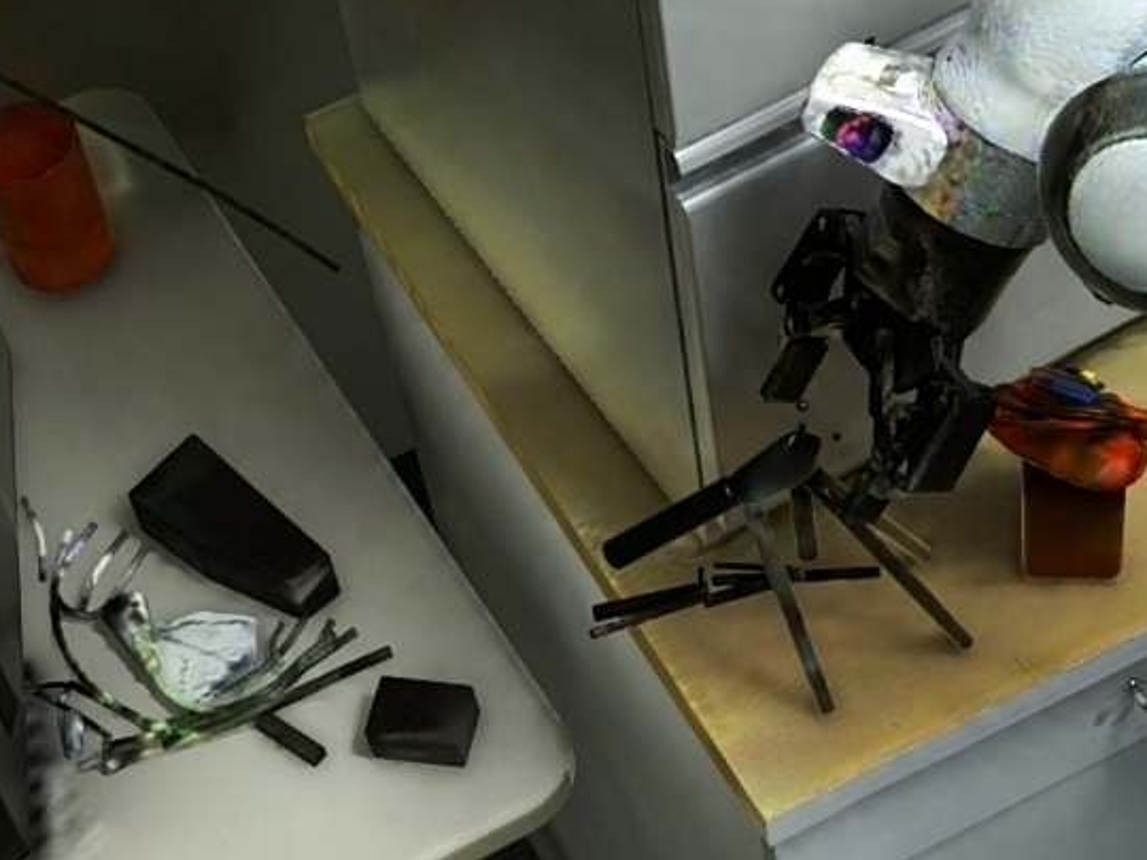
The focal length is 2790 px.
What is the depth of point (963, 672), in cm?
155.2
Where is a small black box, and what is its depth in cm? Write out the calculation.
Position in the image: (423, 712)
Endpoints: (368, 715), (475, 727)
Size in the image = sqrt((475 - 368)**2 + (727 - 715)**2) = 108 px
Physical size ~ 6.8 cm
Depth = focal length * physical size / size in the image = 2790 * 6.8 / 108 = 175.7 cm
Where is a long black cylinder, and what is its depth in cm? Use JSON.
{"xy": [752, 476], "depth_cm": 139.0}
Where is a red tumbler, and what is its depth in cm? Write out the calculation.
Position in the image: (41, 200)
Endpoints: (7, 106), (71, 288)
Size in the image = sqrt((71 - 7)**2 + (288 - 106)**2) = 193 px
Physical size ~ 14.2 cm
Depth = focal length * physical size / size in the image = 2790 * 14.2 / 193 = 205.3 cm
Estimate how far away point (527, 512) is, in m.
1.843
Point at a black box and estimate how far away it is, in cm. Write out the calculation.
Position in the image: (268, 568)
Endpoints: (204, 577), (271, 502)
Size in the image = sqrt((271 - 204)**2 + (577 - 502)**2) = 101 px
Physical size ~ 7.2 cm
Depth = focal length * physical size / size in the image = 2790 * 7.2 / 101 = 198.9 cm
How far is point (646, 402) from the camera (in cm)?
160.3
